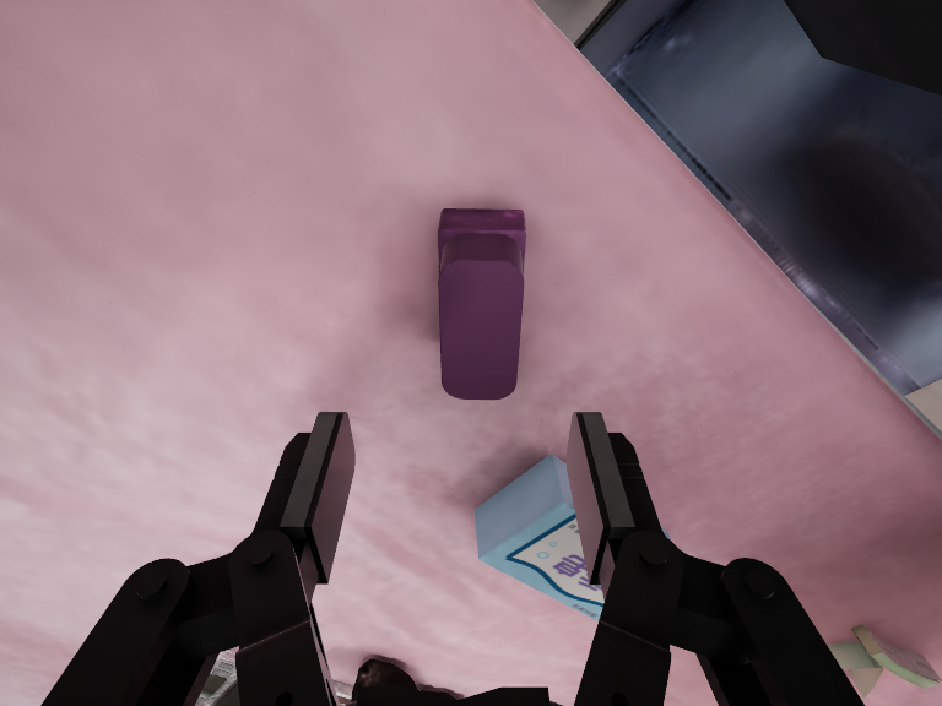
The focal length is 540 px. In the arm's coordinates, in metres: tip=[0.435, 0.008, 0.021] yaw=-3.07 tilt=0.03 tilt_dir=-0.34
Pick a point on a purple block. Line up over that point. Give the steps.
Purple block: pixel (482, 302)
Going straight down, the gripper lands at: (466, 329)
Offset right in the image ≈ 0.006 m
Offset up in the image ≈ 0.012 m
Image right, in the arm's axes = (cos(yaw), sin(yaw)) = (cos(-3.07), sin(-3.07)) = (-0.997, -0.072)
Image up, in the arm's axes = (-sin(yaw), cos(yaw)) = (0.072, -0.997)
Move = offset right * image right + offset up * image up = 0.006 * (-0.997, -0.072) + 0.012 * (0.072, -0.997) = (-0.005, -0.012) m
New position = tip + move = (0.435, 0.008) + (-0.005, -0.012) = (0.430, -0.004) m
Length of the move = sqrt((-0.005)^2 + (-0.012)^2) = 0.013 m
Already lined up (within 0.02 m)? 0.013 < 0.02, so yes
